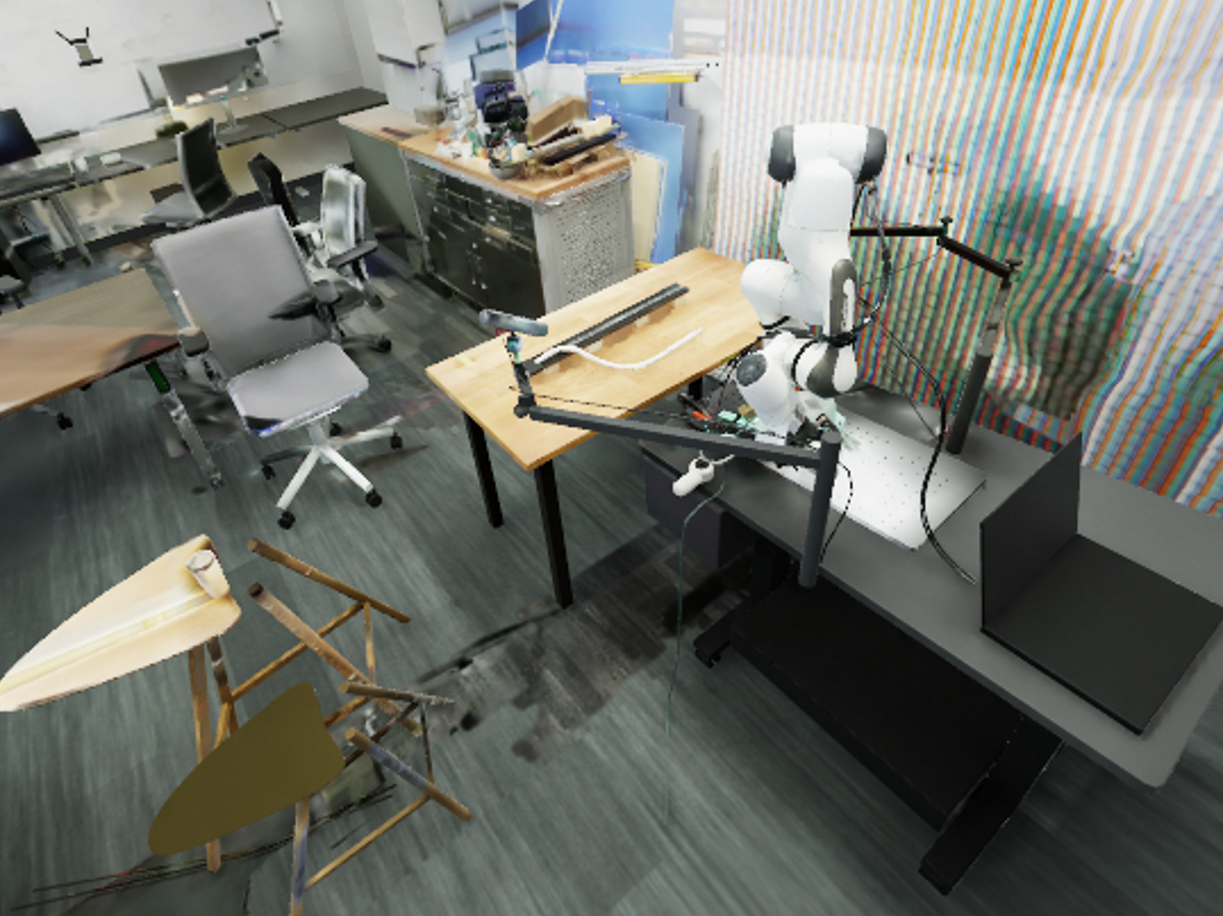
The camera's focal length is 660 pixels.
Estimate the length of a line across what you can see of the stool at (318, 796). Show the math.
Real size ≈ 41.3 cm
Edge pixels: (257, 714), (360, 852)
Apparent size = √((360 - 257)² + (852 - 714)²) = 172 px
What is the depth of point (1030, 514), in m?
1.187
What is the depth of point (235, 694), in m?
1.828
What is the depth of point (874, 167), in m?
1.215
